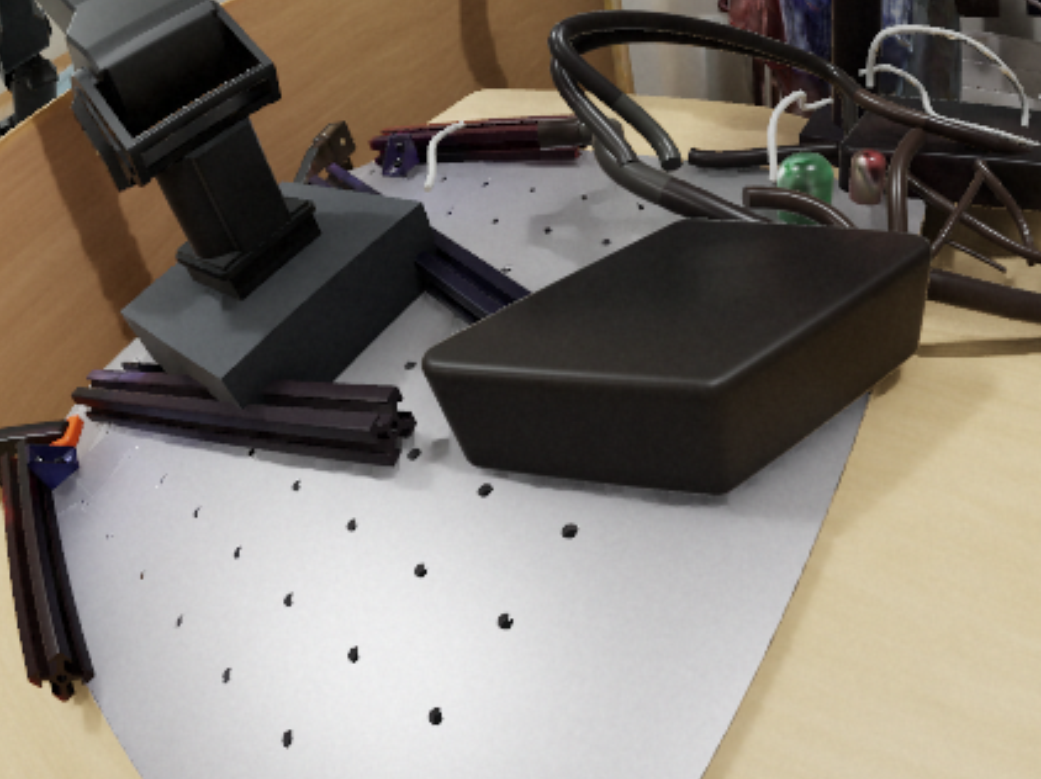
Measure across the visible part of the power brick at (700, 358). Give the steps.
True size ≈ 9.8 cm
Endpoints: (641, 239), (758, 472)
Size in the image = sqrt((758 - 641)^2 + (472 - 239)^2) = 261 px
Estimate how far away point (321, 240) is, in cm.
31.7
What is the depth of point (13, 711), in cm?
18.9
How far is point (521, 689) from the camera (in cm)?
18.6
